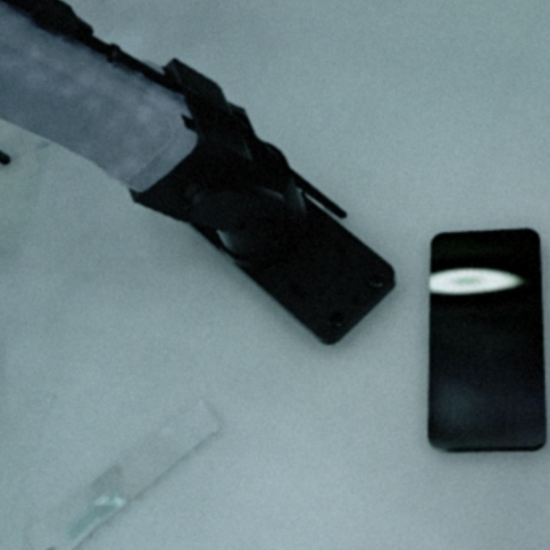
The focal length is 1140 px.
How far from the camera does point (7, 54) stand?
573 millimetres

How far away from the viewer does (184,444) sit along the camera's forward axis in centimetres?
75.3

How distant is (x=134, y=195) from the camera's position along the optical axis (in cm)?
68.3

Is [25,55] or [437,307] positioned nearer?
[25,55]

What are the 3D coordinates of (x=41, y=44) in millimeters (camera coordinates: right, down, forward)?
(-116, -115, 584)

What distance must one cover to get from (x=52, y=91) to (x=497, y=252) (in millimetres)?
316

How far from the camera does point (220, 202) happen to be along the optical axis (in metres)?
0.684

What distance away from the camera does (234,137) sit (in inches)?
27.16

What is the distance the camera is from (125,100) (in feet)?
2.055

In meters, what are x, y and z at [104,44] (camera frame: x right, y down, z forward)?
(-0.090, -0.122, 0.620)

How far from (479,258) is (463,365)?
0.078 meters

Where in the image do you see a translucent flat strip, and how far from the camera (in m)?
(129, 483), 0.749 m

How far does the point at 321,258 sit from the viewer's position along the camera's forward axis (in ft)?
2.547

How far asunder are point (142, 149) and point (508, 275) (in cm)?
25.8

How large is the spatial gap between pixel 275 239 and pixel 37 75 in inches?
8.82

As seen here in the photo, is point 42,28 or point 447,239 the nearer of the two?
point 42,28

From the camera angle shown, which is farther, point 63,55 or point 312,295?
point 312,295

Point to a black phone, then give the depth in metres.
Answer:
[483, 336], 0.732 metres

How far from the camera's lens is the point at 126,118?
0.633m
